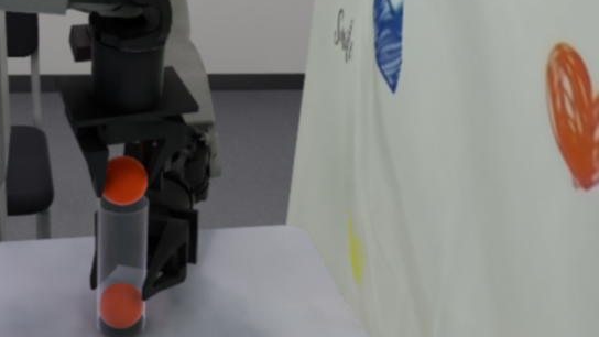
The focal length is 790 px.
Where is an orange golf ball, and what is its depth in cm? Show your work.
Position in the image: (127, 174)
Edge pixels: (122, 204), (130, 157)
Apparent size = sqrt((130 - 122)^2 + (204 - 157)^2) = 48 px
True size: about 4.1 cm
Distance from the camera = focal length * true size / apparent size = 790 * 4.1 / 48 = 67.5 cm
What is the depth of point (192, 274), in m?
0.862
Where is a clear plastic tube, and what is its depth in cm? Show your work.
Position in the image: (121, 221)
Edge pixels: (96, 267), (146, 267)
Apparent size = 146 - 96 = 50 px
True size: about 4.5 cm
Distance from the camera = focal length * true size / apparent size = 790 * 4.5 / 50 = 71.1 cm
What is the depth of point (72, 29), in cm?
69.6
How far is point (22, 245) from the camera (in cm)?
88.9
